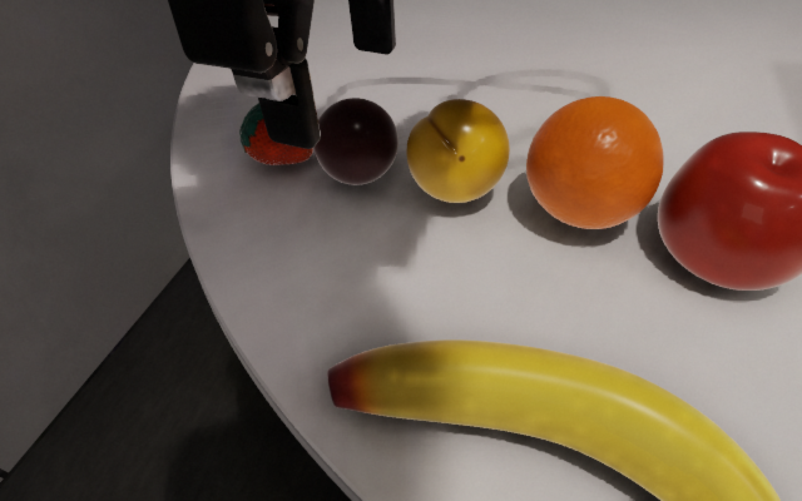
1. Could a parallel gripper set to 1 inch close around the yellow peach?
no
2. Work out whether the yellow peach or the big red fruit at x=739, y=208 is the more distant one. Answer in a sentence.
Between the yellow peach and the big red fruit at x=739, y=208, the one lying at greater depth is the yellow peach.
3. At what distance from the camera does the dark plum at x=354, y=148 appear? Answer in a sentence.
In this image, the depth of the dark plum at x=354, y=148 is roughly 11.2 inches.
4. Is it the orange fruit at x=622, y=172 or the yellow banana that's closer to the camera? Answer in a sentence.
Of the orange fruit at x=622, y=172 and the yellow banana, the one in front from the camera's view is the yellow banana.
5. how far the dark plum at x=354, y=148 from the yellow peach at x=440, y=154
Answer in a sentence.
The distance from the dark plum at x=354, y=148 to the yellow peach at x=440, y=154 is 2.1 inches.
